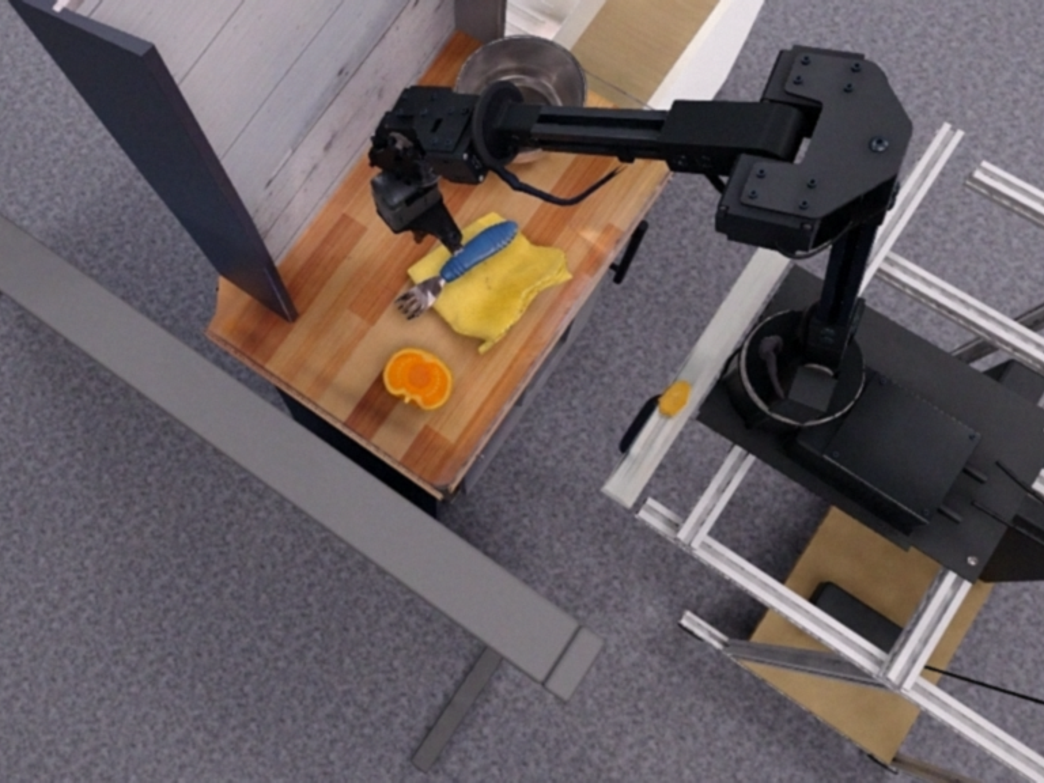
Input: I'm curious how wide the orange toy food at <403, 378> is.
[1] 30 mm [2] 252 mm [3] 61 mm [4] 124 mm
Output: 3
